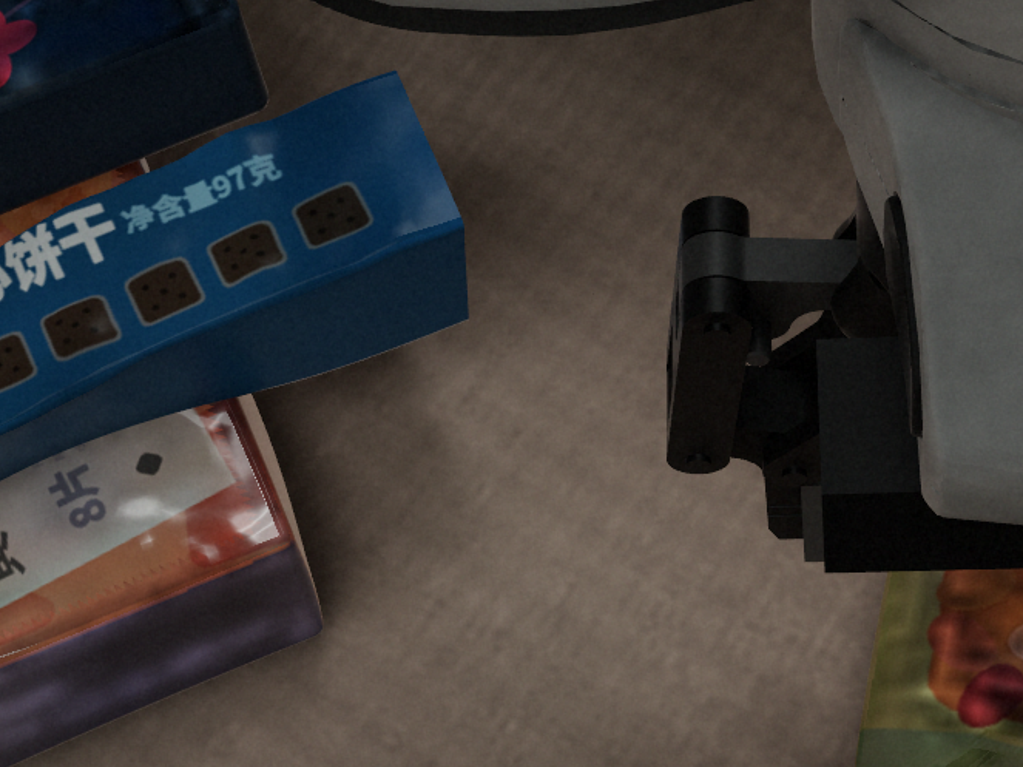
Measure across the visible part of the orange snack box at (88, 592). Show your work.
Physical span ~ 6.1 cm
Endpoints: (33, 464), (138, 709)
Span in the image = sqrt((138 - 33)**2 + (709 - 464)**2) = 267 px
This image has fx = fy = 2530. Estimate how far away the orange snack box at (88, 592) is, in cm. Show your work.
Distance = focal length * physical span / span in the image = 2530 * 6.1 / 267 = 57.8 cm
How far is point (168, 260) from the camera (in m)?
0.55
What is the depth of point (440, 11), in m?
0.30
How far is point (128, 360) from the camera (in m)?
0.54
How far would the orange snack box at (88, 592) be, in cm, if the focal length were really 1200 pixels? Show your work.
Distance = focal length * physical span / span in the image = 1200 * 6.1 / 267 = 27.4 cm
